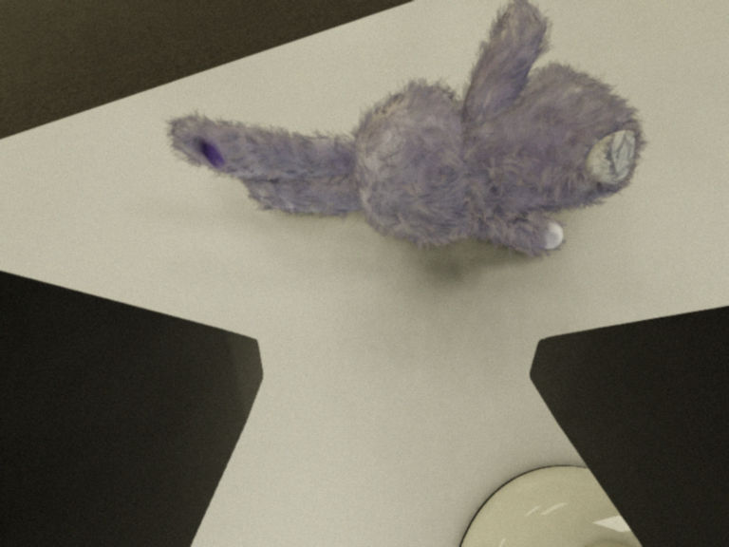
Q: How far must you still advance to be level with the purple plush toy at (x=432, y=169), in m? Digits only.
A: 0.181
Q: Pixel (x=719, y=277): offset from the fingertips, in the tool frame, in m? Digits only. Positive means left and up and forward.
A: -0.315, -0.084, +0.208
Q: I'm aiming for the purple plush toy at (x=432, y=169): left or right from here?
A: right
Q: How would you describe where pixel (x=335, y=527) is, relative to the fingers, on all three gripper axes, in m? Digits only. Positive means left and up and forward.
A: +0.027, -0.188, +0.058
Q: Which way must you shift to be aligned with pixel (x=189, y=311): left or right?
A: left
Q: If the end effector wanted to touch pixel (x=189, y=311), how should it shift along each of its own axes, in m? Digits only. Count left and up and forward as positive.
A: +0.155, -0.099, +0.175
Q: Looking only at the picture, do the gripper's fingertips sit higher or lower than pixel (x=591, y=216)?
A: Lower
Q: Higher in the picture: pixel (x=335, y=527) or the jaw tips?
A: The jaw tips
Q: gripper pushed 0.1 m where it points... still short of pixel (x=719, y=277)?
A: Yes
